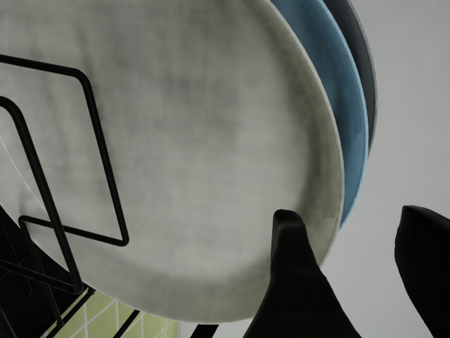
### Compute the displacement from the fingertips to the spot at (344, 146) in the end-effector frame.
0.7 inches right, 0.2 inches up, 2.1 inches forward

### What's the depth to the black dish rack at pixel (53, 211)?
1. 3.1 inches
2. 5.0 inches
2

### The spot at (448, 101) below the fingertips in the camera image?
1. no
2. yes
1

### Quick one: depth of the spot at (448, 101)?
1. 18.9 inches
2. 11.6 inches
2

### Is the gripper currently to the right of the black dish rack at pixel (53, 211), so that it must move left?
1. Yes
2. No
1

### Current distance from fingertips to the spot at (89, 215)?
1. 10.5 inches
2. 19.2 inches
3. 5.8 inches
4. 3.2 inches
3

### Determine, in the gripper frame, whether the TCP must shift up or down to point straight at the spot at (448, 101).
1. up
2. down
2

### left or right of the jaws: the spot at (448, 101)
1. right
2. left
1

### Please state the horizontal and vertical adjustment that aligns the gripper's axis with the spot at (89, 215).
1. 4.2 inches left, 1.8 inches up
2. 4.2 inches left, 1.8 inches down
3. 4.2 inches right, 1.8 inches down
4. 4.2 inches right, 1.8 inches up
2

